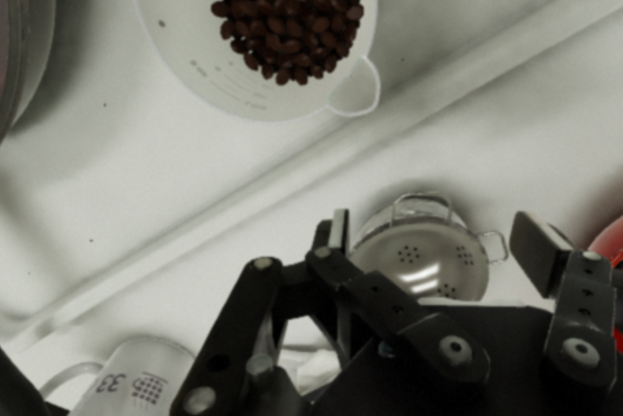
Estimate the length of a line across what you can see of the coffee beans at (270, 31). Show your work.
Actual span ≈ 6.5 cm
Edges: (220, 31), (357, 31)
Span in pixels = 357 − 220 = 137 px
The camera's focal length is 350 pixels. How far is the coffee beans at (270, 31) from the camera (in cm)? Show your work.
Distance from the camera = focal length × actual span ÷ span in pixels = 350 × 6.5 ÷ 137 = 16.6 cm
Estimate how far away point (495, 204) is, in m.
0.254
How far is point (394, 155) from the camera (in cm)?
23.7
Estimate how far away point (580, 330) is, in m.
0.077
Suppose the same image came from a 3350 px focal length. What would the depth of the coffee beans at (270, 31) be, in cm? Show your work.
Distance from the camera = focal length × actual span ÷ span in pixels = 3350 × 6.5 ÷ 137 = 158.9 cm
